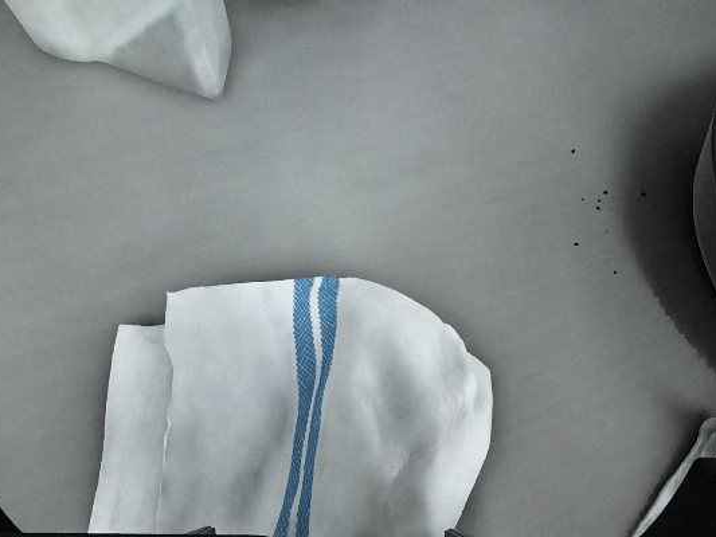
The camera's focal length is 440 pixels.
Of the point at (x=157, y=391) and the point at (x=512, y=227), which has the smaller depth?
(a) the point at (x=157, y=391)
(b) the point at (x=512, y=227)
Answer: (a)
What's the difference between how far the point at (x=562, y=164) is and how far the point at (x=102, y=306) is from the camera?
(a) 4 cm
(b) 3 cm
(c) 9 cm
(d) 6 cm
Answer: (d)
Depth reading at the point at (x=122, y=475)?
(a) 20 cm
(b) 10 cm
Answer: (a)
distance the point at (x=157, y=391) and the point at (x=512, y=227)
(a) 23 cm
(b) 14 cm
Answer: (a)
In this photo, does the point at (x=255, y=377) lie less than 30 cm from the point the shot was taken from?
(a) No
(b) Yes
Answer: (b)
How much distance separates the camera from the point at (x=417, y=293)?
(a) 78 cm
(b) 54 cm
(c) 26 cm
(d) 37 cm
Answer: (c)
